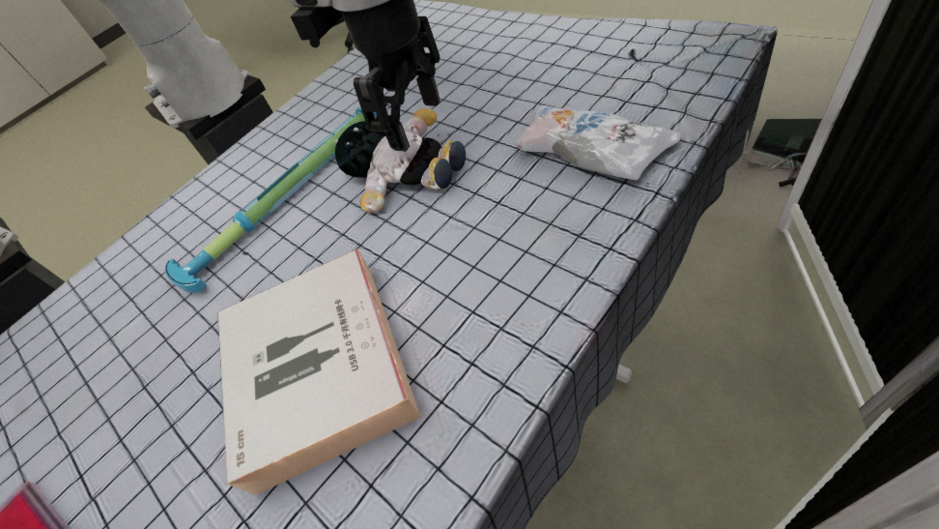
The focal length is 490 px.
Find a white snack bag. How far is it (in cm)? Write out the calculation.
Pixel: (588, 133)
Opposite edges: (532, 123), (655, 156)
Size in pixels = sqrt((655 - 532)**2 + (156 - 123)**2) = 127 px
Physical size ~ 16.3 cm
Distance = focal length * physical size / size in pixels = 490 * 16.3 / 127 = 62.9 cm
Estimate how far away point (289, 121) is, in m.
0.86
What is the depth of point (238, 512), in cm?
44.2
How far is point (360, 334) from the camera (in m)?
0.48
